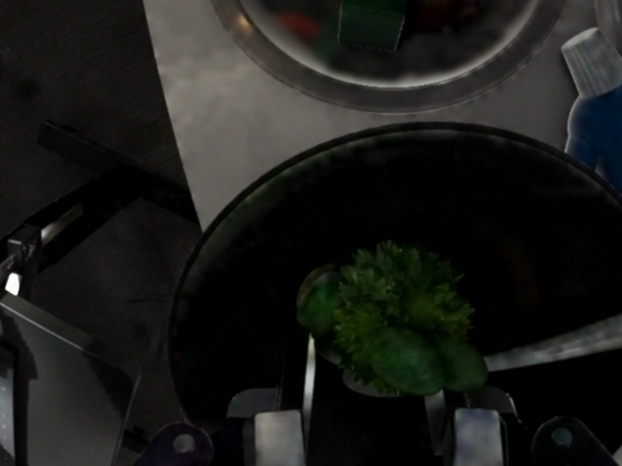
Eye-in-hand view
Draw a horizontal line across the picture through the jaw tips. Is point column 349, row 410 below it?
yes
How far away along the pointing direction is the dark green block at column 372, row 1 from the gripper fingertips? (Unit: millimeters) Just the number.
119
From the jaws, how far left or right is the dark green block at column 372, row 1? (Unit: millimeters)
5 to the right
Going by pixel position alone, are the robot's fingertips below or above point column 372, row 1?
below
